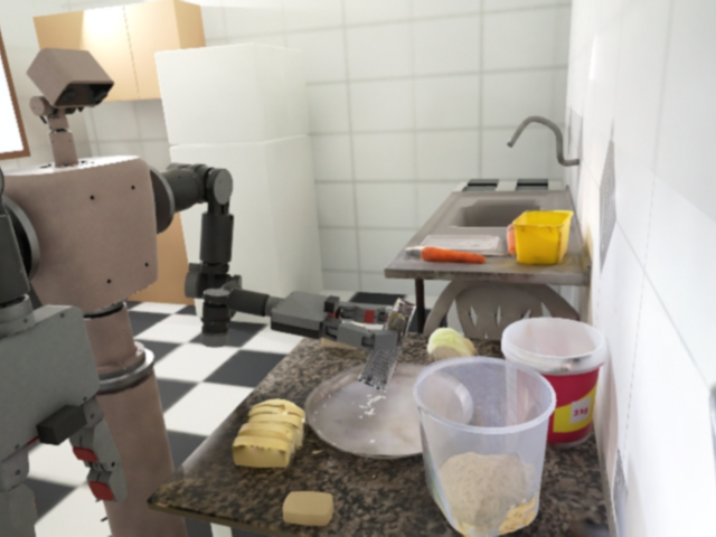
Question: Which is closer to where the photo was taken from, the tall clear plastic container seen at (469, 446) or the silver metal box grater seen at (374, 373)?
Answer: The tall clear plastic container

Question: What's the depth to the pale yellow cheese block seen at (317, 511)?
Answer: 81.9 cm

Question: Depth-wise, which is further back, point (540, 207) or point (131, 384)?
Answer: Point (540, 207)

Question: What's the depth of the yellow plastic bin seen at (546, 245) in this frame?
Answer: 136.3 cm

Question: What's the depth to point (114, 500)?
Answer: 68.2 cm

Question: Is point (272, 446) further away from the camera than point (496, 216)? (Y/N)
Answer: N

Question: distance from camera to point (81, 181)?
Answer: 93.0 cm

